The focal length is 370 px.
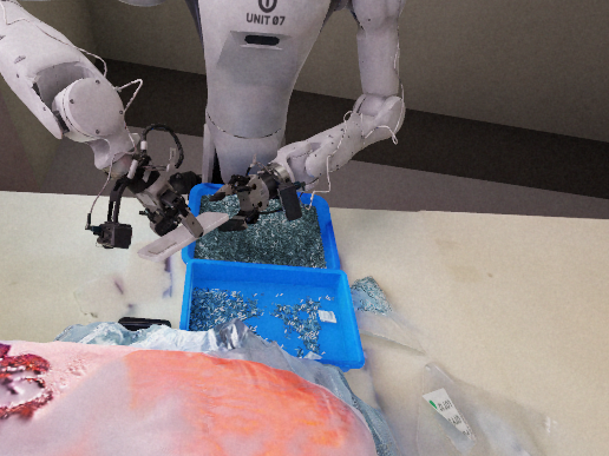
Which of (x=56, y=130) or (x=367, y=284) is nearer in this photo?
(x=56, y=130)

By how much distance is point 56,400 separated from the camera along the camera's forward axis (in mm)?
342

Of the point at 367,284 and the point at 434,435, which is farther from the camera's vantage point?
the point at 367,284

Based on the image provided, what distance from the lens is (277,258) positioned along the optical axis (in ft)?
3.029

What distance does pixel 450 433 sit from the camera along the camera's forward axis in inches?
28.26

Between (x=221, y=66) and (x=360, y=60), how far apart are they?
0.336m

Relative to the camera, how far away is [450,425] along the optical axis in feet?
2.388

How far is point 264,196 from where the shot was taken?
78.3 centimetres

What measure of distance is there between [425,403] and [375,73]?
2.455 feet

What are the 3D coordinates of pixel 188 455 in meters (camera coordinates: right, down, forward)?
(-0.115, 0.225, 0.337)

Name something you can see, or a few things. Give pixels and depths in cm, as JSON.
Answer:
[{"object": "blue tray", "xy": [332, 336], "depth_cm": 82.3}, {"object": "clear bag", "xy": [459, 436], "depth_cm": 71.8}]

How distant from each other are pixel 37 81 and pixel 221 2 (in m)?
0.377

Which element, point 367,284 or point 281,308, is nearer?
point 281,308

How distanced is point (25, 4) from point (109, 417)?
2.189 meters

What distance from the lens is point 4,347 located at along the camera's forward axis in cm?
37.8

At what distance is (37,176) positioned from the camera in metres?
1.828

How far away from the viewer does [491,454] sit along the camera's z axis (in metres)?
0.717

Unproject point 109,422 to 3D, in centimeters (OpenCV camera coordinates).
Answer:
(-20.0, 19.9, 34.2)
